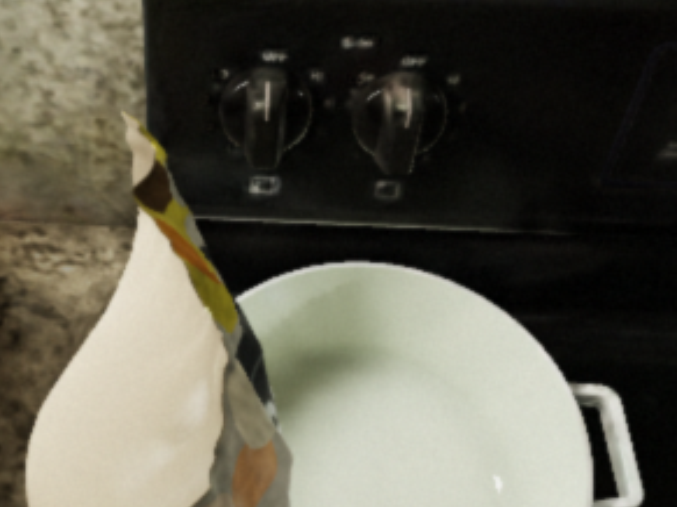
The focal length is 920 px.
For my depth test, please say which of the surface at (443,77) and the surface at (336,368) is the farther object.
The surface at (336,368) is deeper.
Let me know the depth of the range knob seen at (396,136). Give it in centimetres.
Roughly 50.9 centimeters from the viewpoint.
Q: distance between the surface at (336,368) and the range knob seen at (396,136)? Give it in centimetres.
The distance is about 21.5 centimeters.
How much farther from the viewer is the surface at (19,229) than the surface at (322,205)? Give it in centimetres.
21.5 centimeters.
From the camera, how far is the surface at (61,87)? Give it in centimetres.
Roughly 66.0 centimeters from the viewpoint.
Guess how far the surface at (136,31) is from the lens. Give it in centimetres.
Estimated at 62.0 centimeters.
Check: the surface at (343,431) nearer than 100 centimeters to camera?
Yes.
